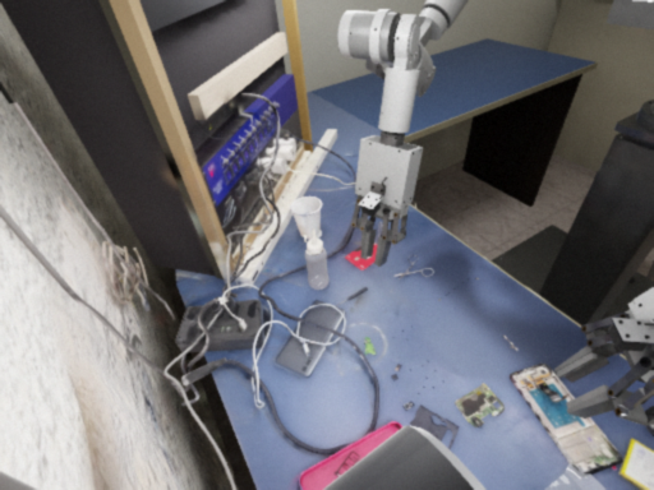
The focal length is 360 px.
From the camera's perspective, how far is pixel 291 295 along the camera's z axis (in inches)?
29.89

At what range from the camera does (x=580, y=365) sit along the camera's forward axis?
43.0cm

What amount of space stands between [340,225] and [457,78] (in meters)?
1.100

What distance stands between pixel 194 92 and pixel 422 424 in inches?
26.25

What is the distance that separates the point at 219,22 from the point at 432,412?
0.789 metres

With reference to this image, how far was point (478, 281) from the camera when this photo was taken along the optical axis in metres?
0.747

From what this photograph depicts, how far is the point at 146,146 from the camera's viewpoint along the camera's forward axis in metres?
0.610

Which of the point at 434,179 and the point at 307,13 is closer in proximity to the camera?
the point at 307,13

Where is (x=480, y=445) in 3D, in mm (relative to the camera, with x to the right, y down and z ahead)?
(222, 291, 524)

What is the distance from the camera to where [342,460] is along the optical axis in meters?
0.522

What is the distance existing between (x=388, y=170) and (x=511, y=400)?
40.8 centimetres

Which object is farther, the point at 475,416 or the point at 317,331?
the point at 317,331

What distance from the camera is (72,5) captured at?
47.9cm

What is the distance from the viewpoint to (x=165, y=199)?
2.262 ft

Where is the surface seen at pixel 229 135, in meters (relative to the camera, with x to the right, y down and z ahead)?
(-0.197, -0.220, 0.731)

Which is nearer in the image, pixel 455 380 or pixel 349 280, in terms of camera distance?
pixel 455 380

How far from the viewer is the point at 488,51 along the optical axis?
1.824 m
